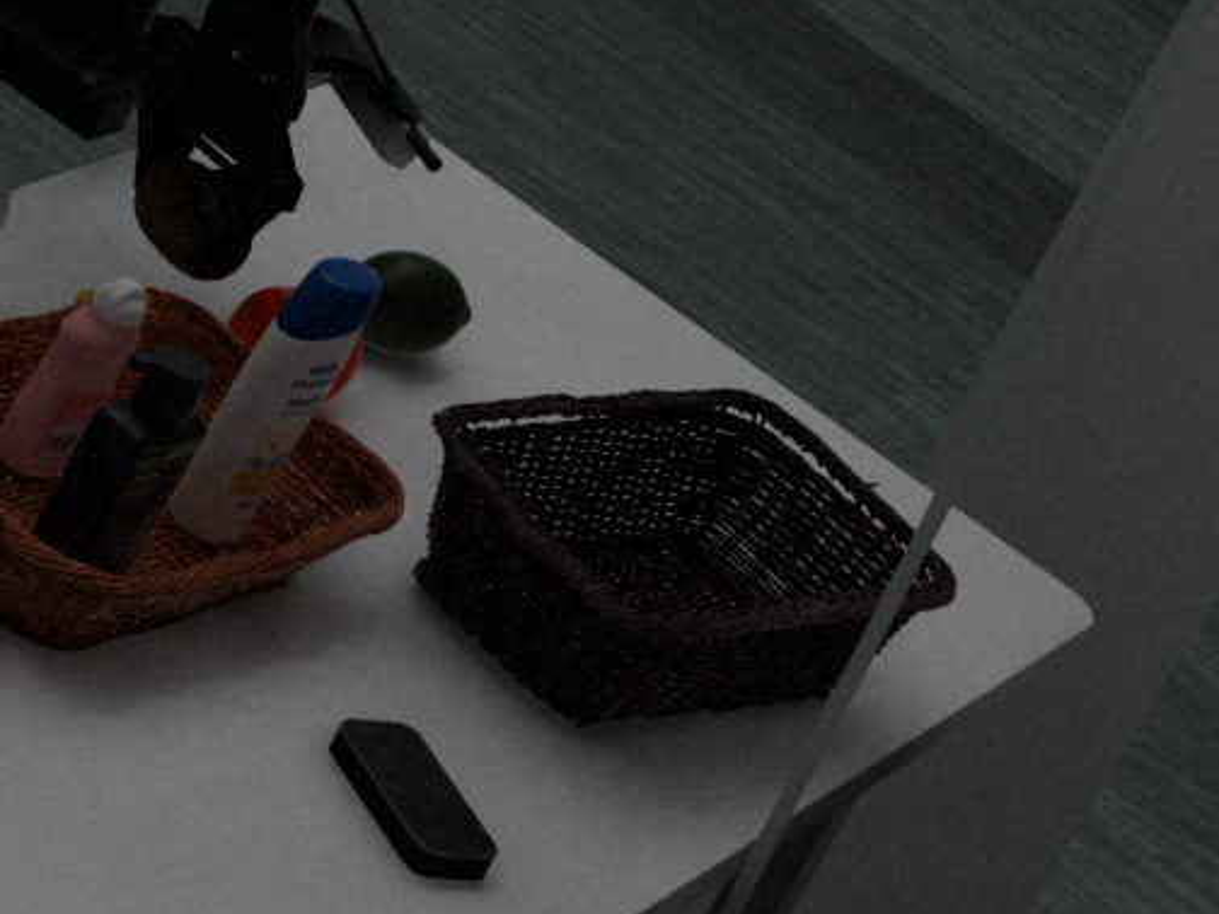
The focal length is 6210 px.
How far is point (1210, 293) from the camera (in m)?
4.196
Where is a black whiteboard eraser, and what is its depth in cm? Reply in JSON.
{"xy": [426, 806], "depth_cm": 319.0}
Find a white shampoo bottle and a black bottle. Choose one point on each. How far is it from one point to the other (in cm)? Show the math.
White shampoo bottle: at (230, 504), depth ≈ 330.7 cm
Black bottle: at (117, 501), depth ≈ 318.0 cm
Difference across the image ≈ 4.7 cm
Depth difference = 330.7 - 318.0 = 12.7 cm
Straight-line distance = sqrt(difference across the image^2 + depth difference^2) = sqrt(4.7^2 + 12.7^2) = 13.5 cm
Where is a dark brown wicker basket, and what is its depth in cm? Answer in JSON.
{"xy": [806, 629], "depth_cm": 342.5}
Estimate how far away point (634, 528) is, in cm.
355.0
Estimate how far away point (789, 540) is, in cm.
356.7
